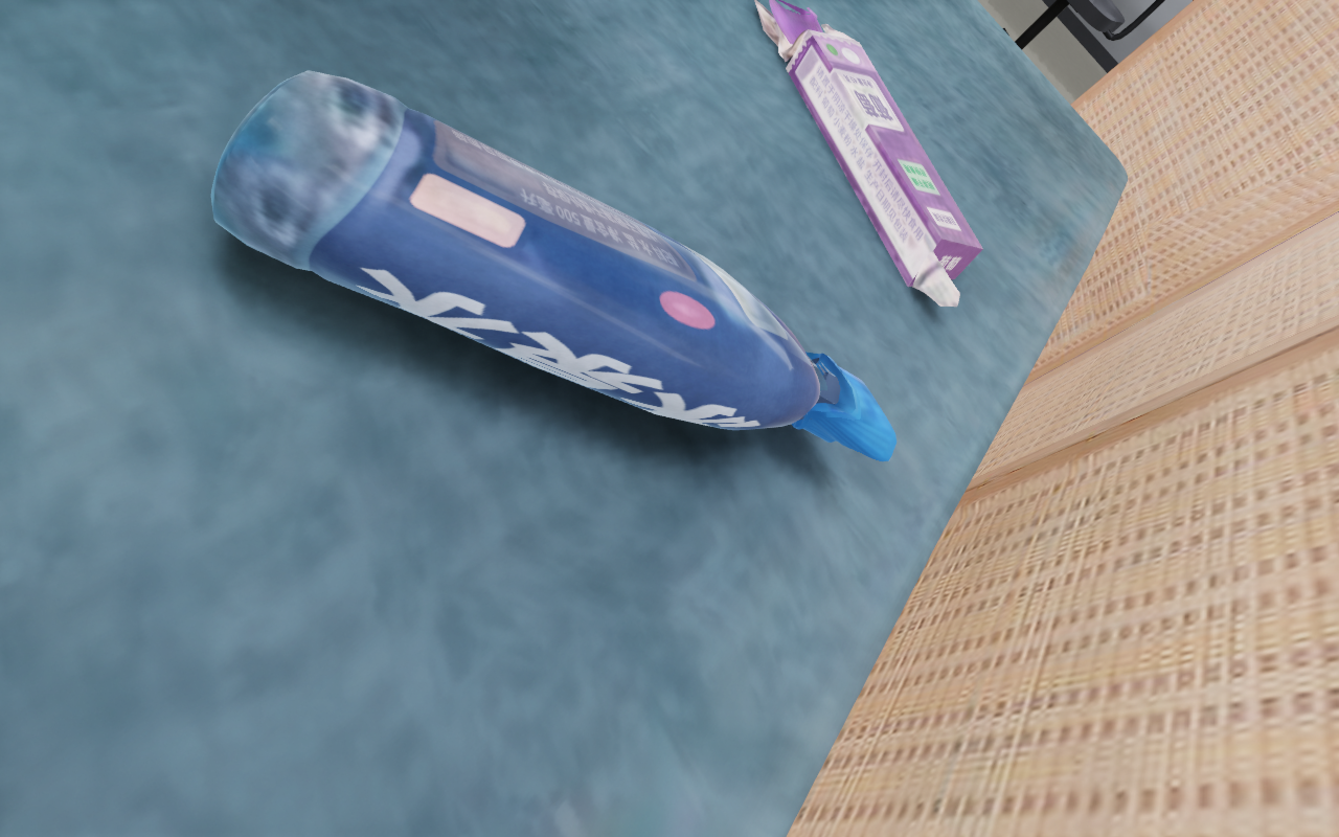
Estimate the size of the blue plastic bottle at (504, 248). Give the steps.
Actual size ≈ 22.1 cm
Endpoints: (232, 135), (839, 387)
Size in pixels = √((839 − 232)² + (387 − 135)²) = 657 px
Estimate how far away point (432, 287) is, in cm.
20.2
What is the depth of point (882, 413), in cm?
28.8
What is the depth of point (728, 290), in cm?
24.9
